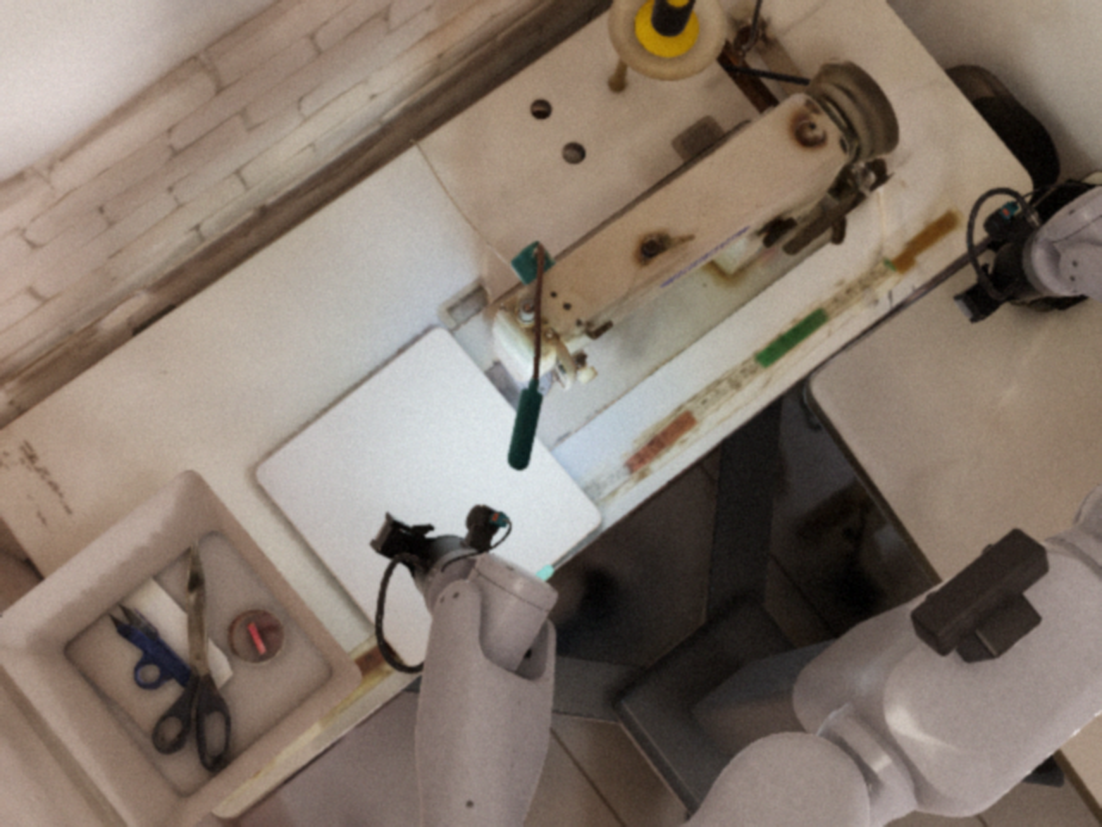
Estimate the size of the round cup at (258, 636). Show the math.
True size: about 6.3 cm
Endpoints: (227, 636), (285, 636)
Size in the image = 285 - 227 = 58 px
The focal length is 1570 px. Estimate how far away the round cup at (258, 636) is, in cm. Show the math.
Distance = focal length * true size / size in the image = 1570 * 6.3 / 58 = 170.5 cm
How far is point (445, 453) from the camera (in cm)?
176.7
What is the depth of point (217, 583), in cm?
172.7
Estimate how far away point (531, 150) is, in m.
1.86
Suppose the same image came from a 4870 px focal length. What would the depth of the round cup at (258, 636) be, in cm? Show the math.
Distance = focal length * true size / size in the image = 4870 * 6.3 / 58 = 529.0 cm
